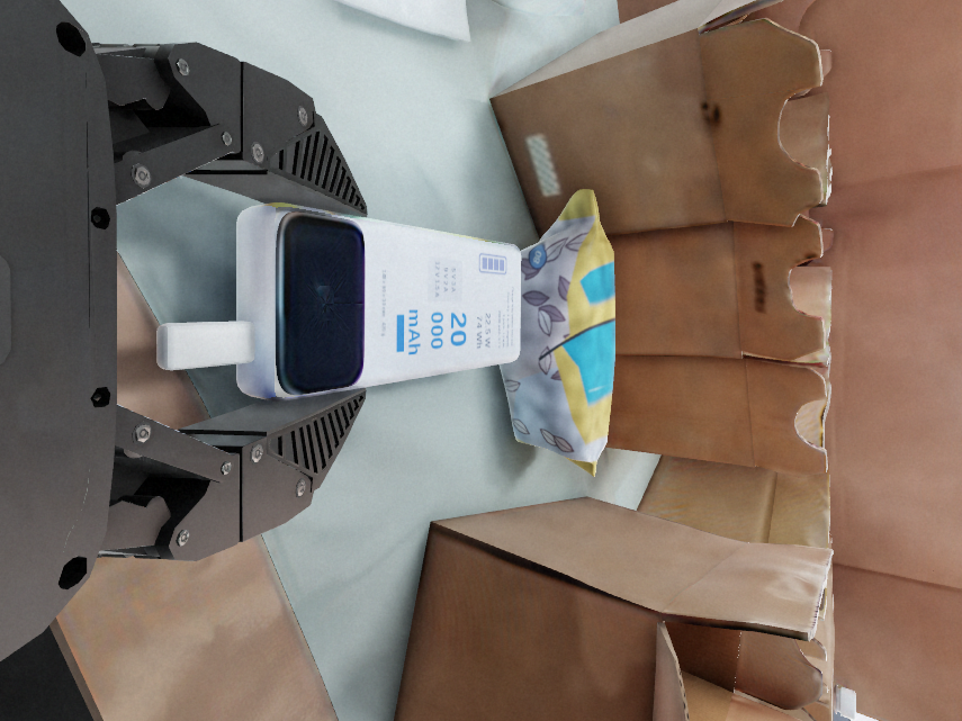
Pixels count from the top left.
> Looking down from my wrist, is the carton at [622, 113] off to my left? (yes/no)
no
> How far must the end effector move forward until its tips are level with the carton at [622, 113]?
about 4.1 inches
